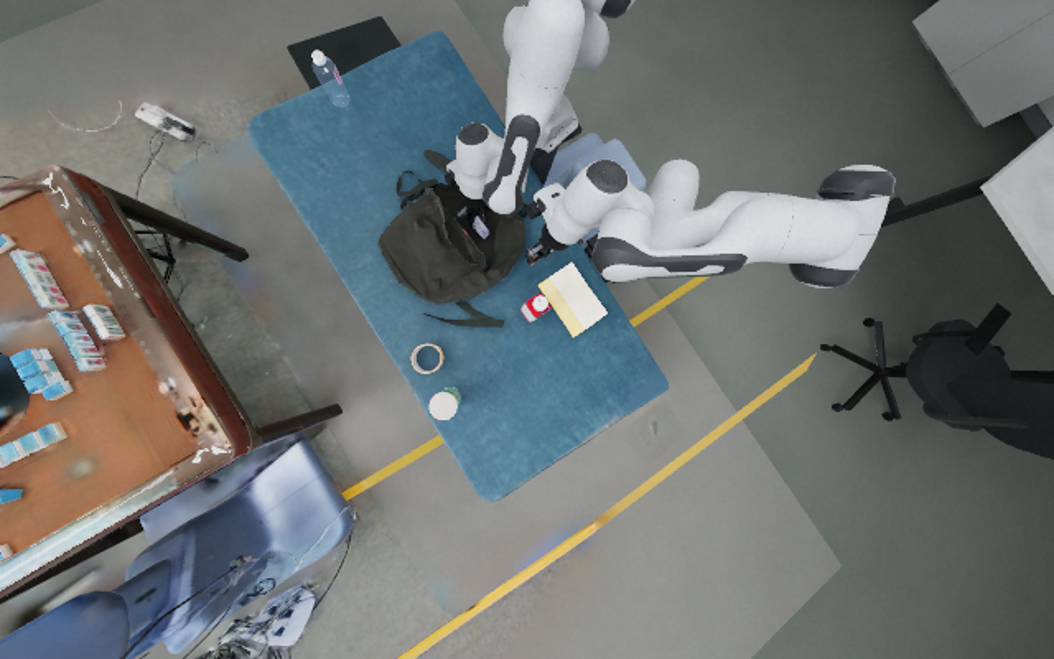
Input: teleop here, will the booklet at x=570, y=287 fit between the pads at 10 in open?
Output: yes
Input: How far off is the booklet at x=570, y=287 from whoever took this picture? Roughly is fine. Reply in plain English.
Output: About 45 in from the camera.
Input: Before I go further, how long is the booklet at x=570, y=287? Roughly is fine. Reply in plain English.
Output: It measures roughly 8 in.
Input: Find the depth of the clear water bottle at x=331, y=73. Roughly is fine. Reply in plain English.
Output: Estimated at 38 in.
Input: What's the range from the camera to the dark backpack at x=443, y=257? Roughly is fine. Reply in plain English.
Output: Maybe 43 in.
